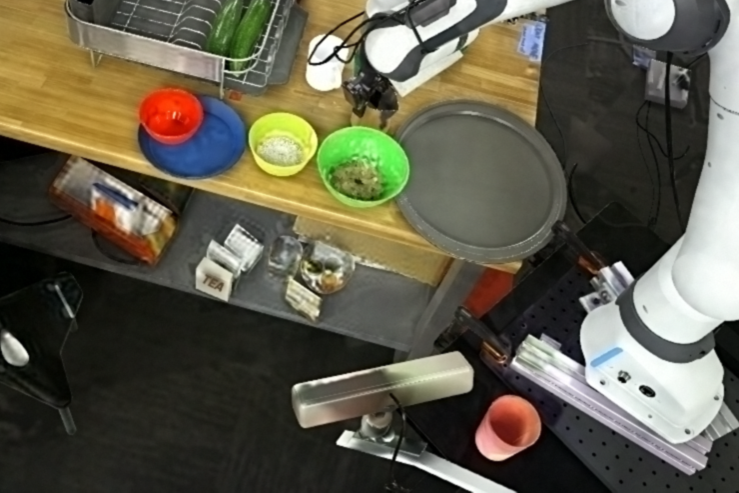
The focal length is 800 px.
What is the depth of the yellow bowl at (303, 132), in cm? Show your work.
True span ≈ 11.8 cm
Edge pixels: (249, 144), (317, 144)
Span in pixels = 317 - 249 = 68 px
Depth = focal length × true span / span in pixels = 800 × 11.8 / 68 = 138.8 cm
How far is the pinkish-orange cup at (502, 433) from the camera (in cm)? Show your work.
True span ≈ 10.5 cm
Edge pixels: (482, 454), (531, 405)
Span in pixels = √((531 - 482)² + (454 - 405)²) = 69 px
Depth = focal length × true span / span in pixels = 800 × 10.5 / 69 = 121.7 cm
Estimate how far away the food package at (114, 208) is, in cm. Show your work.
True span ≈ 32.8 cm
Edge pixels: (59, 173), (169, 243)
Span in pixels = √((169 - 59)² + (243 - 173)²) = 130 px
Depth = focal length × true span / span in pixels = 800 × 32.8 / 130 = 201.8 cm
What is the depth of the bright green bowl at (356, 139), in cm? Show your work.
True span ≈ 14.5 cm
Edge pixels: (325, 183), (400, 146)
Span in pixels = √((400 - 325)² + (183 - 146)²) = 84 px
Depth = focal length × true span / span in pixels = 800 × 14.5 / 84 = 138.1 cm
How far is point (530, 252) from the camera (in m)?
1.376
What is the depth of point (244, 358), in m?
2.014
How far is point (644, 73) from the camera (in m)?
2.781
